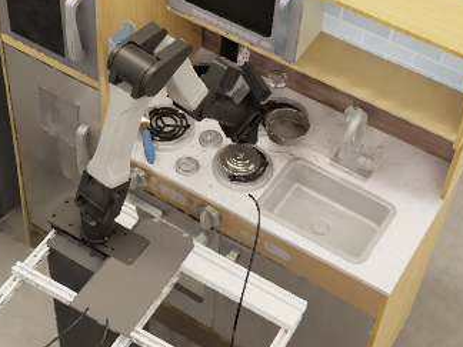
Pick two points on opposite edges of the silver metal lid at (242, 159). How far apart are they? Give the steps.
Actual size ≈ 8.6 cm
Edges: (220, 159), (259, 159)
Apparent size = 259 − 220 = 39 px
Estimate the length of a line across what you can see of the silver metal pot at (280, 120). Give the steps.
Actual size ≈ 9.6 cm
Edges: (265, 118), (305, 135)
Apparent size = √((305 − 265)² + (135 − 118)²) = 43 px
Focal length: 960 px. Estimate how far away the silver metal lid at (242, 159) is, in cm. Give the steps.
Distance from the camera = focal length × actual size / apparent size = 960 × 8.6 / 39 = 211.7 cm
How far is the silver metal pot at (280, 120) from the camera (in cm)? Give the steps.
Distance from the camera = focal length × actual size / apparent size = 960 × 9.6 / 43 = 214.3 cm
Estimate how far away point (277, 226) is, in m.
2.00
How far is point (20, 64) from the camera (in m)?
2.12
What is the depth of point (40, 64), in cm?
207.8
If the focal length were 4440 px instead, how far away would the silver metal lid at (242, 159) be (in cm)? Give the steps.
Distance from the camera = focal length × actual size / apparent size = 4440 × 8.6 / 39 = 979.1 cm
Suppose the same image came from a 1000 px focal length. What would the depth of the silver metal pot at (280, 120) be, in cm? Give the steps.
Distance from the camera = focal length × actual size / apparent size = 1000 × 9.6 / 43 = 223.3 cm
